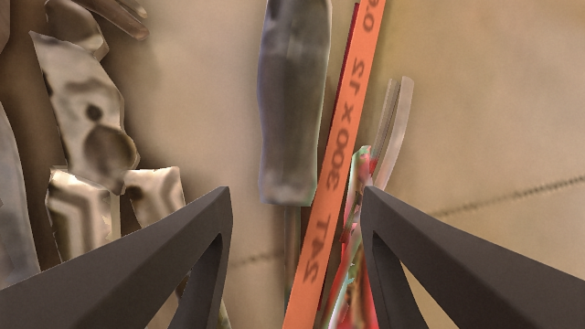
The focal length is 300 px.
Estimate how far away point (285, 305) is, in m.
0.147
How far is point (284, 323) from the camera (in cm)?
13.8
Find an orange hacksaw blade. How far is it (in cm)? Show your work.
Position in the image: (359, 73)
Edge pixels: (322, 161), (349, 168)
Size in the image = sqrt((349 - 322)^2 + (168 - 161)^2) = 28 px
Actual size ≈ 1.5 cm
Depth = focal length * actual size / size in the image = 300 * 1.5 / 28 = 16.1 cm
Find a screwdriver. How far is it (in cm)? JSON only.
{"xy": [285, 39], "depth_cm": 12.9}
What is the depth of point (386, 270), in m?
0.078
